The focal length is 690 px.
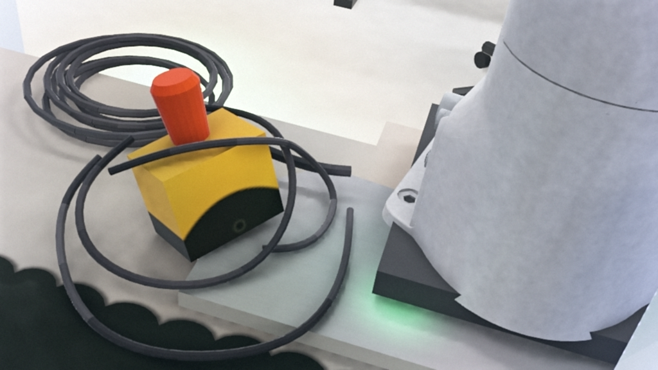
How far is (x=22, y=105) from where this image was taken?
55.1cm

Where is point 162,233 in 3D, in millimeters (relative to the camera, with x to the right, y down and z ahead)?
(-107, 31, 443)

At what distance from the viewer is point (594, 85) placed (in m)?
0.307

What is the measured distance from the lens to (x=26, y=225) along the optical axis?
44.7 centimetres

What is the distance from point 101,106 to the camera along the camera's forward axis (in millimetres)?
523

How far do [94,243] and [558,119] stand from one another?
0.954 feet

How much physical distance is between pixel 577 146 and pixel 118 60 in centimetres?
41.8

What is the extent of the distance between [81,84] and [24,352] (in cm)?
27.7

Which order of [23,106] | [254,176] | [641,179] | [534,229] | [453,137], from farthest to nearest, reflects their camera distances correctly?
[23,106] → [254,176] → [453,137] → [534,229] → [641,179]

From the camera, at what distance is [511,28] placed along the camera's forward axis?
1.103 feet

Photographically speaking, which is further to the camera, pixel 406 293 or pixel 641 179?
pixel 406 293

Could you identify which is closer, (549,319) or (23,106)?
(549,319)

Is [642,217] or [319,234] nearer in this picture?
[642,217]

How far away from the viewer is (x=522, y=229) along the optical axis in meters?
0.359

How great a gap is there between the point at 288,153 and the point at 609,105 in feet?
0.664

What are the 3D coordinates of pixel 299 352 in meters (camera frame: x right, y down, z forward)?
(-0.017, 0.095, 0.394)

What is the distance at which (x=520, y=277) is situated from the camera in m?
0.370

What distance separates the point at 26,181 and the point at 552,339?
0.359 m

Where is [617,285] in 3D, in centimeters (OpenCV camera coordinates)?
(15.6, 5.4, 37.4)

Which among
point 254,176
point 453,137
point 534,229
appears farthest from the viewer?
point 254,176

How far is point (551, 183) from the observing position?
1.116 ft

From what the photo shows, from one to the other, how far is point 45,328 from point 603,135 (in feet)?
1.014

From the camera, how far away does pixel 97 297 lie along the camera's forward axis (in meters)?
0.406
